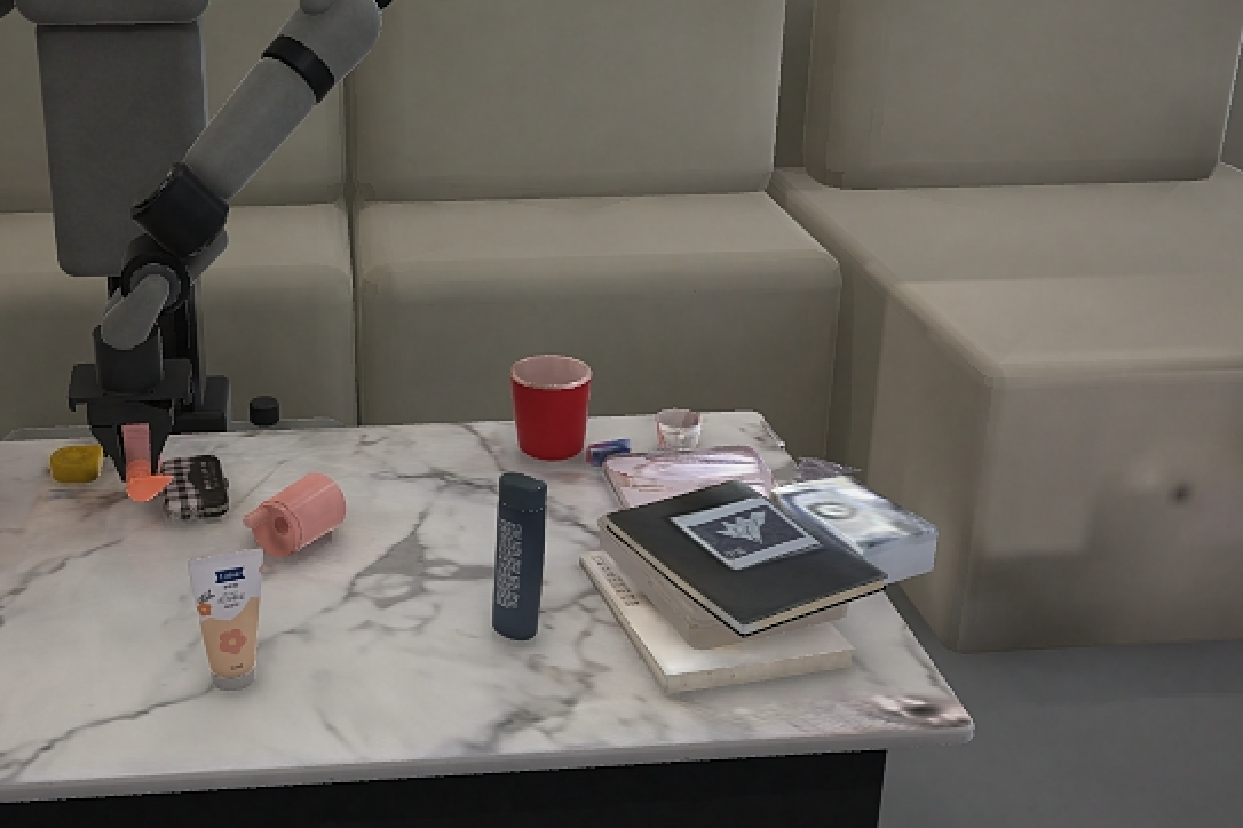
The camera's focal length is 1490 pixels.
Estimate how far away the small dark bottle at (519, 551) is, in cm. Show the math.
Real size ≈ 13.3 cm
Edges: (515, 640), (524, 473)
Size in pixels = √((524 - 515)² + (640 - 473)²) = 167 px
Distance from the camera = focal length · real size / size in pixels = 1490 · 13.3 / 167 = 118.7 cm
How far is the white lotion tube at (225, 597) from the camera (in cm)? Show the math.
Real size ≈ 9.4 cm
Edges: (225, 553), (225, 676)
Size in pixels = 676 - 553 = 123 px
Distance from the camera = focal length · real size / size in pixels = 1490 · 9.4 / 123 = 113.9 cm
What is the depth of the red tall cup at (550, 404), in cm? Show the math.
Real size ≈ 11.0 cm
Edges: (550, 355), (550, 461)
Size in pixels = 461 - 355 = 106 px
Distance from the camera = focal length · real size / size in pixels = 1490 · 11.0 / 106 = 154.6 cm
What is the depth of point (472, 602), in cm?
121.6
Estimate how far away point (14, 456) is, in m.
1.478
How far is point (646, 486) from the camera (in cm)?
139.0
